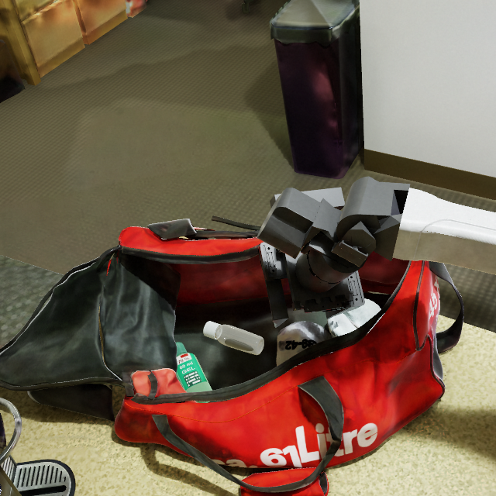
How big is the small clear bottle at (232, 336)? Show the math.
True size ≈ 7.8 cm
Opposite edges: (215, 331), (263, 347)
Apparent size = √((263 − 215)² + (347 − 331)²) = 51 px
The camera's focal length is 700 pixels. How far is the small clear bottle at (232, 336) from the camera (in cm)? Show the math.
Depth = focal length × true size ÷ apparent size = 700 × 7.8 ÷ 51 = 107.1 cm
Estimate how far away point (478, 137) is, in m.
2.445
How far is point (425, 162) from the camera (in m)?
2.634
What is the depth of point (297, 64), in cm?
250.0
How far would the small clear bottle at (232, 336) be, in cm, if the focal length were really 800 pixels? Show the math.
Depth = focal length × true size ÷ apparent size = 800 × 7.8 ÷ 51 = 122.4 cm
